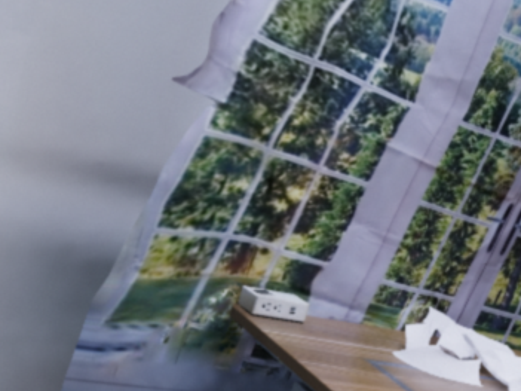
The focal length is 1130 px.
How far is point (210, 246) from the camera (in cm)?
243.4
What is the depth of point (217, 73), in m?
2.235
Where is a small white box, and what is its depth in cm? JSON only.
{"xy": [253, 298], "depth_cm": 245.3}
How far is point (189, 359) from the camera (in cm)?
255.1
